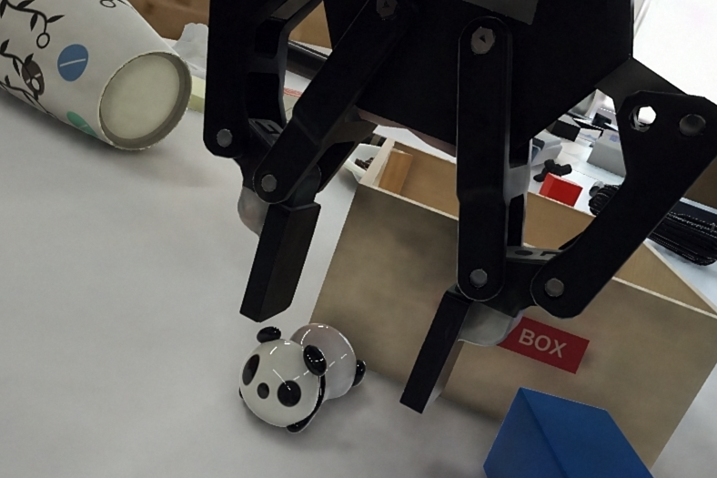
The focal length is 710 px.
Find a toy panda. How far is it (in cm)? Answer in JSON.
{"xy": [270, 388], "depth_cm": 19.3}
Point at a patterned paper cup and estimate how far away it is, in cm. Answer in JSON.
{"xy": [73, 40], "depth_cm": 36.4}
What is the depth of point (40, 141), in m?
0.360
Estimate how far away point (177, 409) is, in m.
0.194
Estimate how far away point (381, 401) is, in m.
0.236
